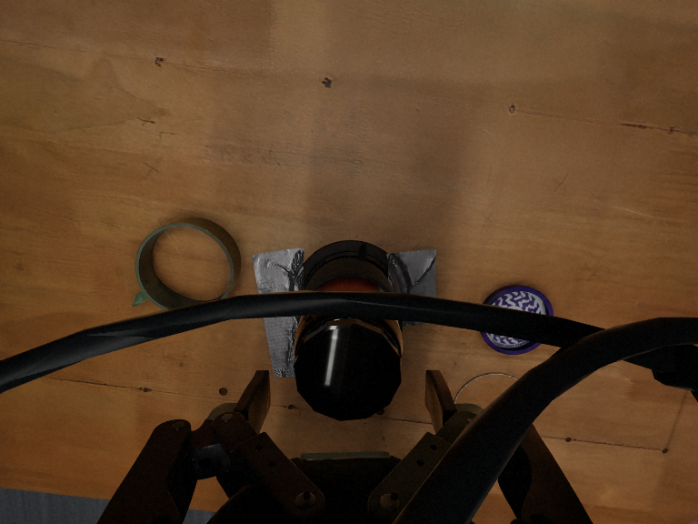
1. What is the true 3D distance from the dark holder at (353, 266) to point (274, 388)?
16.4 cm.
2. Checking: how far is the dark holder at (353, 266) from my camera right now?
27.4 cm.
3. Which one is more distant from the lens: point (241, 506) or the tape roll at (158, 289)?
The tape roll at (158, 289).
